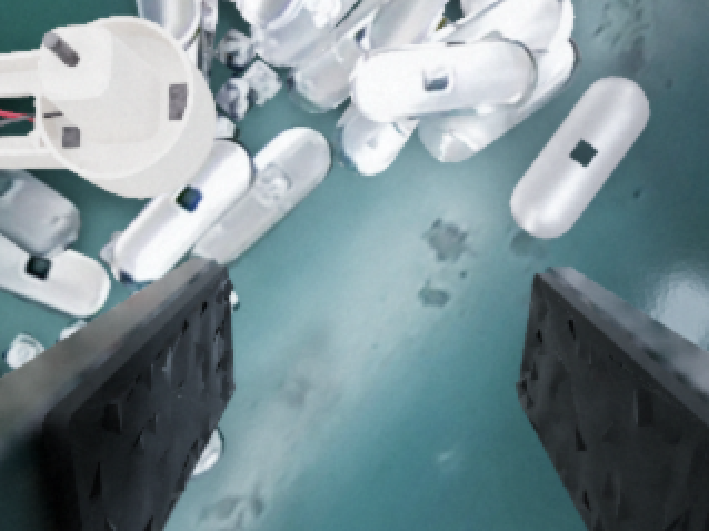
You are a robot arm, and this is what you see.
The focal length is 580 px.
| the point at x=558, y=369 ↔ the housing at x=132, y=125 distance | 4.8 in |
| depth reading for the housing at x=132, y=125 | 5.9 in |
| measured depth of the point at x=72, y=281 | 6.6 in |
